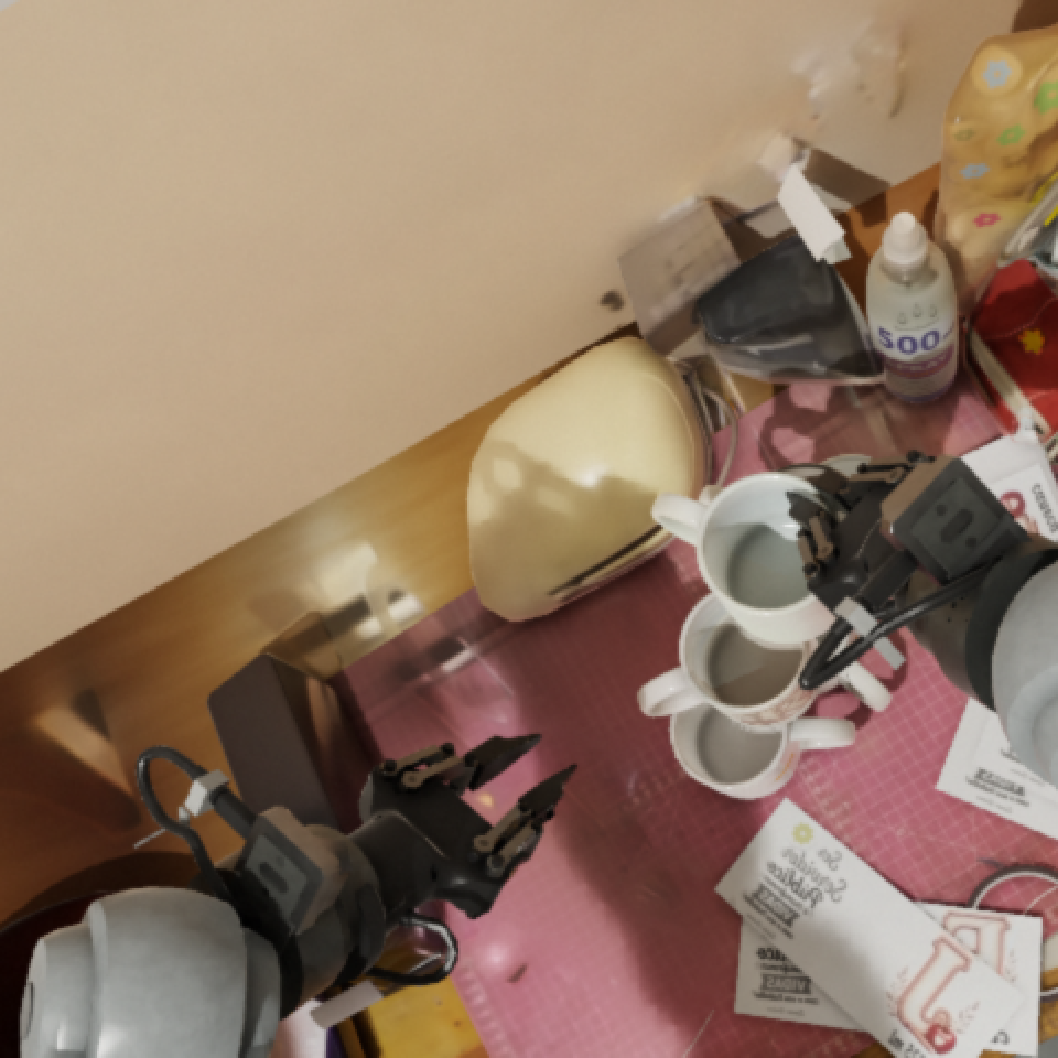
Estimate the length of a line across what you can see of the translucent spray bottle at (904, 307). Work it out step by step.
True size ≈ 6.1 cm
Endpoints: (866, 311), (956, 303)
Size in the image = √((956 - 866)² + (311 - 303)²) = 90 px
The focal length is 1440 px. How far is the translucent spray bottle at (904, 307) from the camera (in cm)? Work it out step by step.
Distance = focal length · true size / size in the image = 1440 · 6.1 / 90 = 97.6 cm
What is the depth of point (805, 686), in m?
0.591
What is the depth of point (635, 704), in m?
1.112
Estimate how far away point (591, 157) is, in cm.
100.4
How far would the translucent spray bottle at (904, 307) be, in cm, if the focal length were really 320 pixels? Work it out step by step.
Distance = focal length · true size / size in the image = 320 · 6.1 / 90 = 21.7 cm
